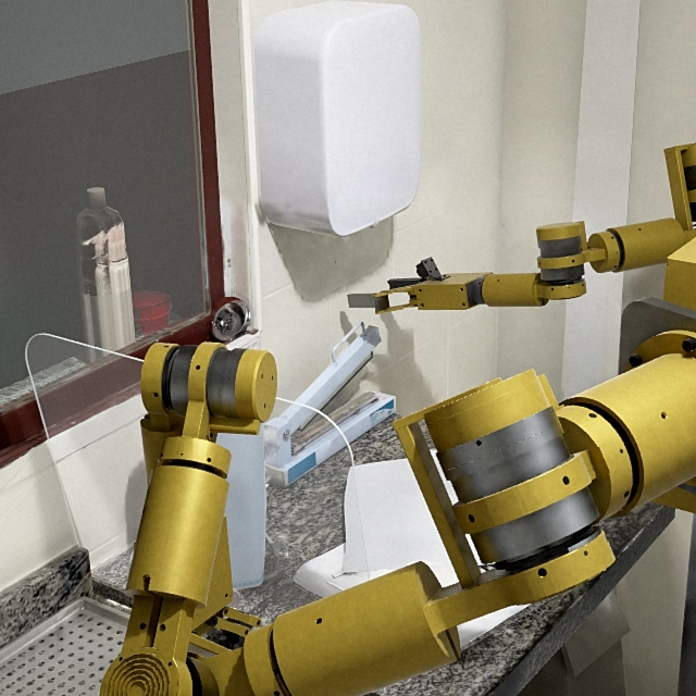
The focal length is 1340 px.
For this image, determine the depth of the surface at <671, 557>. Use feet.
8.6
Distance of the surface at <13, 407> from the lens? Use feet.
5.6
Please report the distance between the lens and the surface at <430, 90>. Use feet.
7.5
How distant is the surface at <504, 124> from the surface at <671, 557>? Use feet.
3.0
